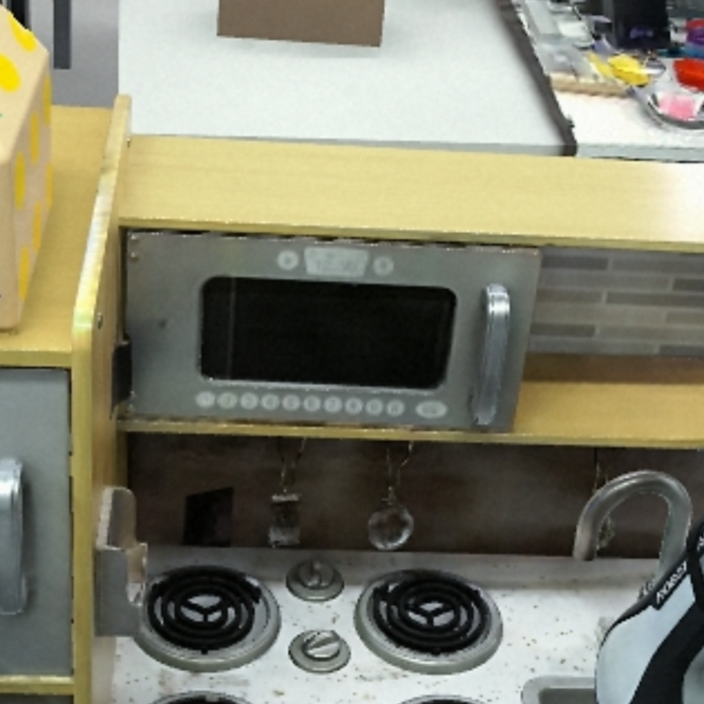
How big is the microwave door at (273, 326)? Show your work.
Actual size ≈ 30.9 cm
Endpoints: (125, 320), (529, 337)
Size in the image = √((529 − 125)² + (337 − 320)²) = 404 px
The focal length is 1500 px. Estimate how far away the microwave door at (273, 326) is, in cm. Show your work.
Depth = focal length × actual size / size in the image = 1500 × 30.9 / 404 = 114.7 cm
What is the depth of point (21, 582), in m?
0.931
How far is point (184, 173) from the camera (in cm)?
116.3
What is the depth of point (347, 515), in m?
1.430
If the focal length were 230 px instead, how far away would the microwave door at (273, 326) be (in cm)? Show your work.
Depth = focal length × actual size / size in the image = 230 × 30.9 / 404 = 17.6 cm
